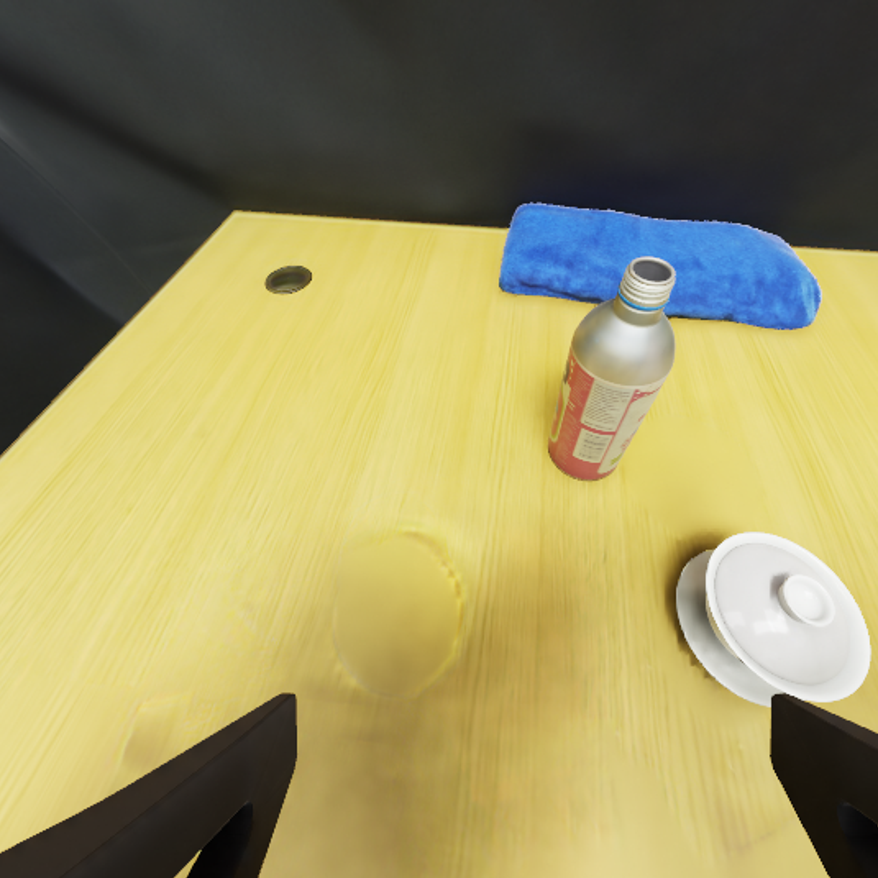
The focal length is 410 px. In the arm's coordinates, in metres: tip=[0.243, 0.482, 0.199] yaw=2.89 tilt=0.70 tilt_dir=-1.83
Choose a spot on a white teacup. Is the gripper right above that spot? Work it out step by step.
White teacup: at (823, 691)
Spot straight below the gripper: (498, 712)
Error right in the image ~ 0.171 m
Error up in the image ~ 0.009 m
Image right, in the arm's axes = (cos(yaw), sin(yaw)) = (cos(2.89), sin(2.89)) = (-0.969, 0.249)
Image up, in the arm's axes = (-sin(yaw), cos(yaw)) = (-0.249, -0.969)
Move = error right * image right + error up * image up = 0.171 * (-0.969, 0.249) + 0.009 * (-0.249, -0.969) = (-0.168, 0.034) m
New position = tip + move = (0.243, 0.482) + (-0.168, 0.034) = (0.075, 0.516) m
Length of the move = sqrt((-0.168)**2 + 0.034**2) = 0.171 m
Lined up (within 0.02 m)? 0.171 >= 0.02, so no
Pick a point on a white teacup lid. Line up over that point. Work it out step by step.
White teacup lid: at (791, 599)
Spot straight below the gripper: (498, 712)
Error right in the image ~ 0.163 m
Error up in the image ~ 0.050 m
Image right, in the arm's axes = (cos(yaw), sin(yaw)) = (cos(2.89), sin(2.89)) = (-0.969, 0.249)
Image up, in the arm's axes = (-sin(yaw), cos(yaw)) = (-0.249, -0.969)
Move = error right * image right + error up * image up = 0.163 * (-0.969, 0.249) + 0.050 * (-0.249, -0.969) = (-0.170, -0.008) m
New position = tip + move = (0.243, 0.482) + (-0.170, -0.008) = (0.073, 0.474) m
Length of the move = sqrt((-0.170)**2 + (-0.008)**2) = 0.170 m
Lined up to begin with (within 0.02 m)? 0.170 >= 0.02, so no
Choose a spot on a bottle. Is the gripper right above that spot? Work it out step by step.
Bottle: at (583, 447)
Spot straight below the gripper: (498, 712)
Error right in the image ~ 0.067 m
Error up in the image ~ 0.159 m
Image right, in the arm's axes = (cos(yaw), sin(yaw)) = (cos(2.89), sin(2.89)) = (-0.969, 0.249)
Image up, in the arm's axes = (-sin(yaw), cos(yaw)) = (-0.249, -0.969)
Move = error right * image right + error up * image up = 0.067 * (-0.969, 0.249) + 0.159 * (-0.249, -0.969) = (-0.105, -0.137) m
New position = tip + move = (0.243, 0.482) + (-0.105, -0.137) = (0.138, 0.345) m
Length of the move = sqrt((-0.105)**2 + (-0.137)**2) = 0.173 m
Lined up (within 0.02 m)? 0.173 >= 0.02, so no
